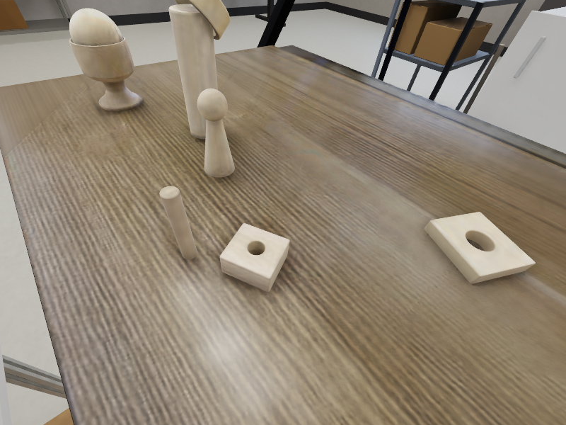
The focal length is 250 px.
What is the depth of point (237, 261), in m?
0.134
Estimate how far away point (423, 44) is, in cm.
127.7
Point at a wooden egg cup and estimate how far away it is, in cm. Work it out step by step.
Location: (106, 60)
Opposite edges: (89, 77), (132, 63)
Apparent size = √((132 − 89)² + (77 − 63)²) = 45 px
Actual size ≈ 4.2 cm
Depth = focal length × actual size ÷ apparent size = 250 × 4.2 ÷ 45 = 23.3 cm
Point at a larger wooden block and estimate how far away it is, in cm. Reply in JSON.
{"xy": [497, 265], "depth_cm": 15.0}
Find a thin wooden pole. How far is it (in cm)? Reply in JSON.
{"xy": [177, 205], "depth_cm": 11.8}
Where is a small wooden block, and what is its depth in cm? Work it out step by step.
Location: (256, 253)
Opposite edges: (228, 243), (281, 267)
Apparent size = √((281 − 228)² + (267 − 243)²) = 58 px
Actual size ≈ 3.3 cm
Depth = focal length × actual size ÷ apparent size = 250 × 3.3 ÷ 58 = 14.2 cm
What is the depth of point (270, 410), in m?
0.106
